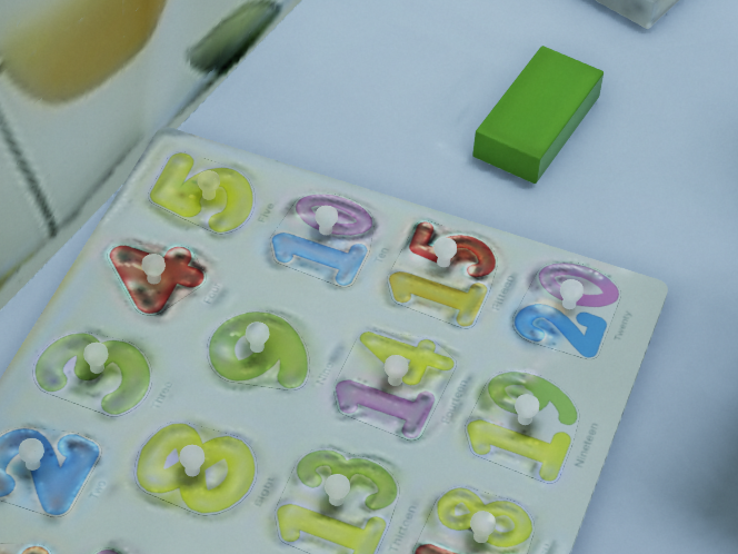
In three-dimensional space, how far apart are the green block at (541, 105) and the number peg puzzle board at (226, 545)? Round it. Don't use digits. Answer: twenty-four centimetres
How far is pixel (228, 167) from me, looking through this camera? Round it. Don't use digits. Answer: eighty-three centimetres
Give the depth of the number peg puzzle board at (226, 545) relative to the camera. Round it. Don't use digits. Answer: seventy-two centimetres
